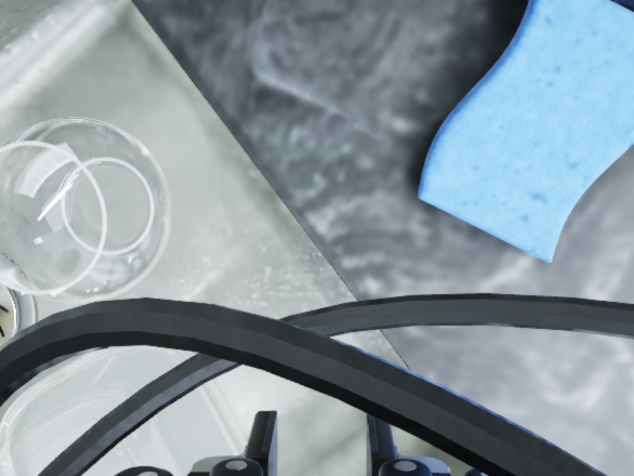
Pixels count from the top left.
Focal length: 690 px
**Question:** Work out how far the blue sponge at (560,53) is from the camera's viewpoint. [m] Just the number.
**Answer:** 0.286

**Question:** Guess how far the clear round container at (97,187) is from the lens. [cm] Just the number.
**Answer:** 38.3

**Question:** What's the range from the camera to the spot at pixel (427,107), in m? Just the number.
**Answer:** 0.329

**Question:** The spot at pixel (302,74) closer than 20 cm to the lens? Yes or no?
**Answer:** No

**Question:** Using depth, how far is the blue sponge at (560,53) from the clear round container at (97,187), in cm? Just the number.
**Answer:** 24.9

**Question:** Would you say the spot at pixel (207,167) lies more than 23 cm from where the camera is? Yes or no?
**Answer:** Yes

